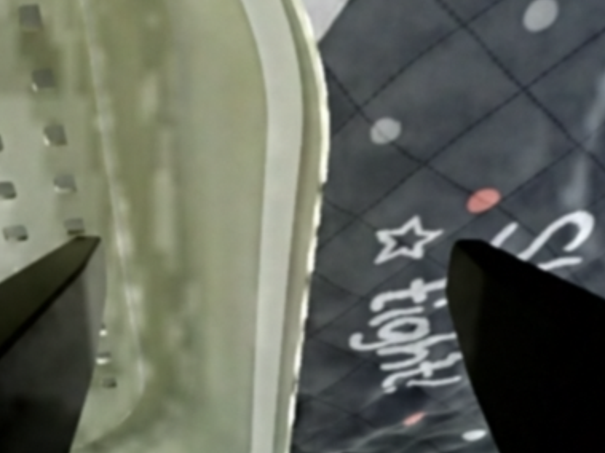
> How far off is the point at 546,200 from whoever took this picture? Use mm. Just the number.
228
> Please estimate how far the point at 575,11 lies from the point at 593,90. Use mm. Just the number.
27
> Camera distance of the point at 593,90? Use mm. Just the number.
197
> distance camera the point at 336,299
Use mm. Just the number.
244
> Give the depth of the point at 415,342 relative to the camera. Use mm. Just the number.
275
